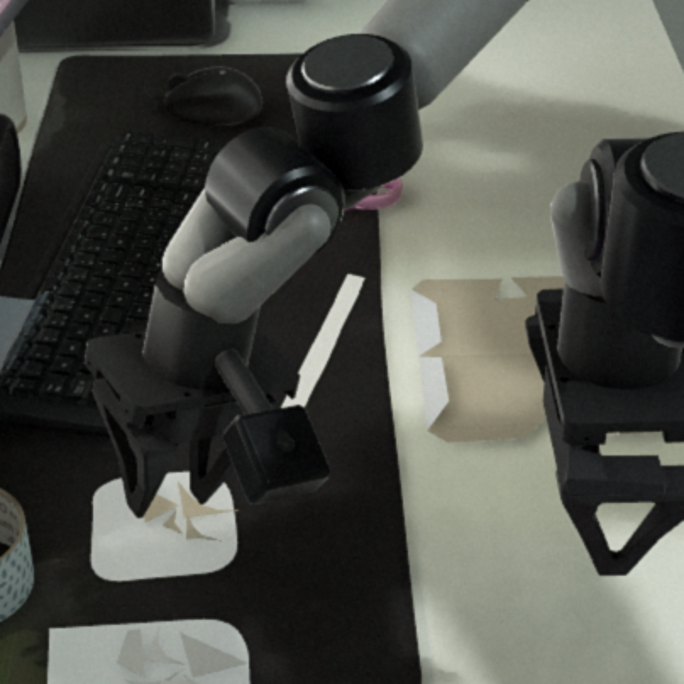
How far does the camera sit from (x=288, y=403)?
3.305 feet

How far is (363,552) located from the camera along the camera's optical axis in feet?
2.954

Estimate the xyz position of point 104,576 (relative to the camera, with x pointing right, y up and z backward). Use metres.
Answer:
(-0.138, -0.136, -0.881)

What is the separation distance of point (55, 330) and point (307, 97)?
0.348 meters

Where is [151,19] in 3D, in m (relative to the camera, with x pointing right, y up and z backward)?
(-0.173, 0.293, -1.400)

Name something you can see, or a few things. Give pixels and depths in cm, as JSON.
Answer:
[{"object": "black mouse", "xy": [231, 107], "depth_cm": 129.3}]

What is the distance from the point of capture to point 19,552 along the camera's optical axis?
84.6 centimetres

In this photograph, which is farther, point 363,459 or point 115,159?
point 115,159

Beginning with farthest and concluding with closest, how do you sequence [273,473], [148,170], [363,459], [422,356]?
[148,170]
[422,356]
[363,459]
[273,473]

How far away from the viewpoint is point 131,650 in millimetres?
833

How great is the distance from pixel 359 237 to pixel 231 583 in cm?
37.0

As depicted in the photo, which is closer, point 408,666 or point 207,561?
point 408,666

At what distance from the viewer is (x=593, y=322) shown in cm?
67.6

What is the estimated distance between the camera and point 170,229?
1.143 m

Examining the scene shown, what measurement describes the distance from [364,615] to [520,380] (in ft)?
0.791

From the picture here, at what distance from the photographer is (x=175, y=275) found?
79.4cm

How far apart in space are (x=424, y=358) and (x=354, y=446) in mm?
105

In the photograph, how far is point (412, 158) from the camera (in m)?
0.790
